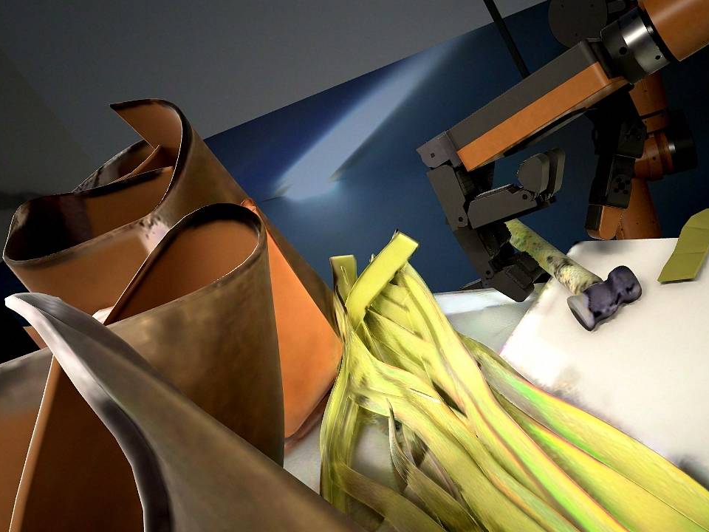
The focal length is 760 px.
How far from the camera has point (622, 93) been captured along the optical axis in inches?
23.97

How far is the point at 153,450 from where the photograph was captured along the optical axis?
141mm

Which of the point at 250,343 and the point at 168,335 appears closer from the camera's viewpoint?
the point at 168,335

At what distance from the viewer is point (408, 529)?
1.757 ft

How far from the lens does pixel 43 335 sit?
211 mm

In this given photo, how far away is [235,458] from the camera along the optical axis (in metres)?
0.238

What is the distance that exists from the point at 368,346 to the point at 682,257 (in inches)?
11.93

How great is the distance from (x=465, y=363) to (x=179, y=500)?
0.508m

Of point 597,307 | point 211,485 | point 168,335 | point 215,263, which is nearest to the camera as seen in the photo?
point 211,485

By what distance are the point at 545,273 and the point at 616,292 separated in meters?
0.831

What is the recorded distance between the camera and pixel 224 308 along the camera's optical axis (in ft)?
1.257

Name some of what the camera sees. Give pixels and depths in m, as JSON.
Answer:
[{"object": "hammer", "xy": [623, 282], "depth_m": 0.591}]

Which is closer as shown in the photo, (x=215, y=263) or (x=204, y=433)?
(x=204, y=433)

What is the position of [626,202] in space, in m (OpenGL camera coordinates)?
(0.226, 0.053, -0.620)

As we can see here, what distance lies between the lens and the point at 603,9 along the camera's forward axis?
131.7 cm

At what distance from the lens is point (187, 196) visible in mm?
577

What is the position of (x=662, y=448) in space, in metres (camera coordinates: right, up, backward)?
(0.196, -0.116, -0.472)

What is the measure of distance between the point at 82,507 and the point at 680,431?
0.358m
